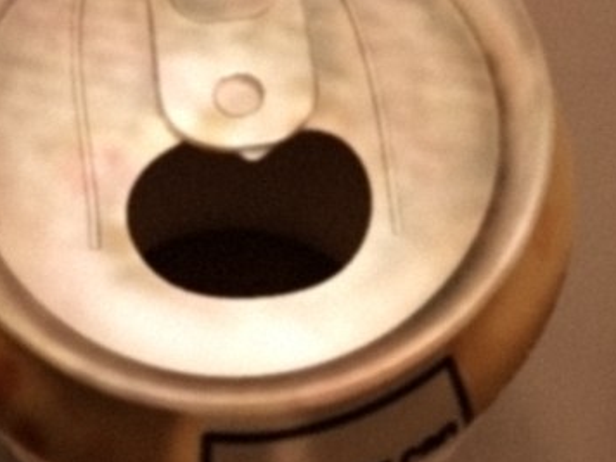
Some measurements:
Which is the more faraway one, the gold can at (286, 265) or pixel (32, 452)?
The gold can at (286, 265)

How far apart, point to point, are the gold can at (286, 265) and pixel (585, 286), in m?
Approx. 0.059 meters

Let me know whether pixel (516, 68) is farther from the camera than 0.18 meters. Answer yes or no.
No

